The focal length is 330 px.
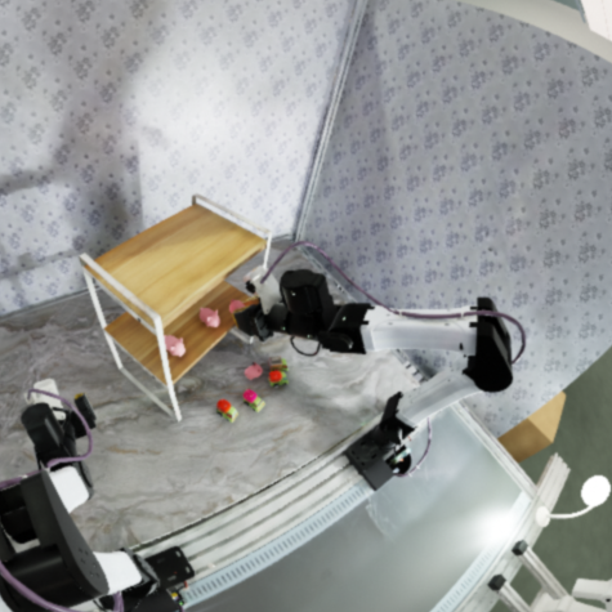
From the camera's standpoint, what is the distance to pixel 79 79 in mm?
467

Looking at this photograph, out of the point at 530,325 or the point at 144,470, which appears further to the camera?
the point at 530,325

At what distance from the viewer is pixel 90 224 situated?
2.406ft

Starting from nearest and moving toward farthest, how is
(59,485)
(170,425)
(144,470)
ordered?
(59,485) < (144,470) < (170,425)

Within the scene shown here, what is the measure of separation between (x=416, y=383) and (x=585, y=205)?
0.64m

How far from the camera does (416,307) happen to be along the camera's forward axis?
95.5 cm

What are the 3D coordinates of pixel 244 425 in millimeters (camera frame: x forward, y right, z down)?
(712, -137, 271)

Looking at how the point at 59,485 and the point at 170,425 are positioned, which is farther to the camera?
the point at 170,425

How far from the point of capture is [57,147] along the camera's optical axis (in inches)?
21.25

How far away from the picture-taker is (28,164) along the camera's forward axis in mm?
515

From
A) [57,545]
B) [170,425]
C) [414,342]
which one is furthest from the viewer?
[170,425]

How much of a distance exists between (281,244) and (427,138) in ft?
2.10

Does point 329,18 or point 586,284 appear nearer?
point 586,284

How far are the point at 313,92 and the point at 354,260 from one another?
563 mm

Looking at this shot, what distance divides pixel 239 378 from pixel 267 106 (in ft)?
2.42

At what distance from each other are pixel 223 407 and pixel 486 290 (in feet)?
2.25

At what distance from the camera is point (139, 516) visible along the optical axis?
20.14 inches

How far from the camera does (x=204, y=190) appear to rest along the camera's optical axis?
0.90m

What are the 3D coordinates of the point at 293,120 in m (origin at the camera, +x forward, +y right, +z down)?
(0.899, -0.035, -0.558)

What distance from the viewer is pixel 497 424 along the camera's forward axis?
2.682 ft

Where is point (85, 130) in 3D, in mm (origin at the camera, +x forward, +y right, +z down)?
(561, -493, -390)

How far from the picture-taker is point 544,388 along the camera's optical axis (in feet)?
2.23

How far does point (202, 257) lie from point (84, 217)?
437mm
